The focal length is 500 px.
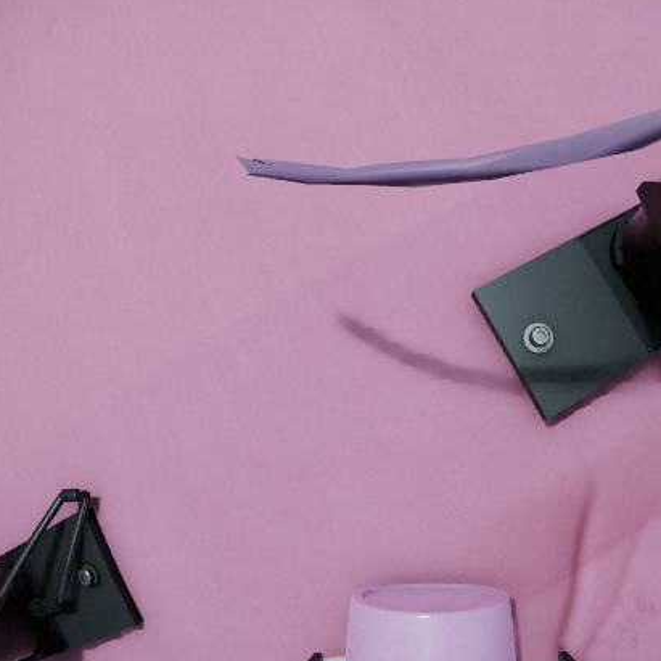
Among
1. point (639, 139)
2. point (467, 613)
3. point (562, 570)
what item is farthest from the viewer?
point (562, 570)

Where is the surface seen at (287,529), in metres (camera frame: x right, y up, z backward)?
(-0.025, -0.101, -0.240)

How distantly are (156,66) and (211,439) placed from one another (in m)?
0.28

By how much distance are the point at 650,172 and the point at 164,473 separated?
1.098 feet

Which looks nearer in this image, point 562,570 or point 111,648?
point 562,570

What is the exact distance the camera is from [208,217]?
0.29 metres

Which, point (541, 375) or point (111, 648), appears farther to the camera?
point (111, 648)

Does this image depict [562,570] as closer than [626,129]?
No

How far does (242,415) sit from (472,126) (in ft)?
0.70

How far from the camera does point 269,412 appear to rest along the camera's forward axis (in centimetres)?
25.6

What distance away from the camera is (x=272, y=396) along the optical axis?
25.8 centimetres

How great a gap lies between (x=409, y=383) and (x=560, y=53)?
24.4cm

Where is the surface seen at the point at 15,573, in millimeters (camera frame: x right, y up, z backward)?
(-193, -136, -230)

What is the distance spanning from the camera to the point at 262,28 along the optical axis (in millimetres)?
324

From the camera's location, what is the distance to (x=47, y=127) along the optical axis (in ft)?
1.14

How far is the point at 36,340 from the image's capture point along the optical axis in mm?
304

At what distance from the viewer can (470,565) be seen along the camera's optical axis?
0.22 meters

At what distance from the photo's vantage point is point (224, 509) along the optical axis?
25.0 centimetres

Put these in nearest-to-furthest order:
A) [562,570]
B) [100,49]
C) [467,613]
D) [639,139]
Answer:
[639,139] < [467,613] < [562,570] < [100,49]

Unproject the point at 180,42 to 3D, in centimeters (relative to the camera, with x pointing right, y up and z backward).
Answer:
(-12.8, 22.3, -33.8)

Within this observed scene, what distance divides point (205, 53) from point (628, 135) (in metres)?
0.33

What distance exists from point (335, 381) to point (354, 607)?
113 millimetres

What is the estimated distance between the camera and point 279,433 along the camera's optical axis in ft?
0.83
